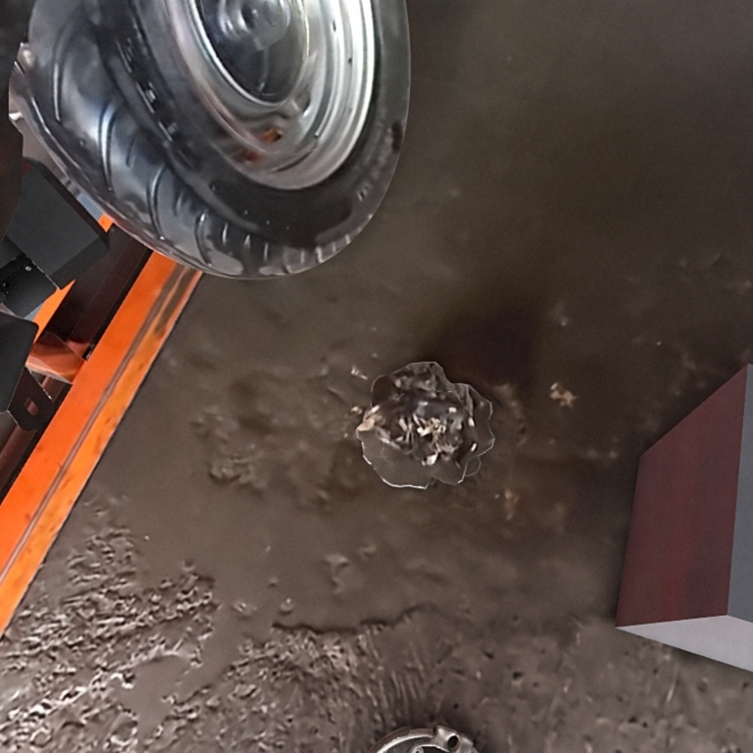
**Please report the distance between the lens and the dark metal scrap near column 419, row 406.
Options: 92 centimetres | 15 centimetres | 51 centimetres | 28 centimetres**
51 centimetres

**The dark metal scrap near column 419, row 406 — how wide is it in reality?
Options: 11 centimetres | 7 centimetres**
11 centimetres

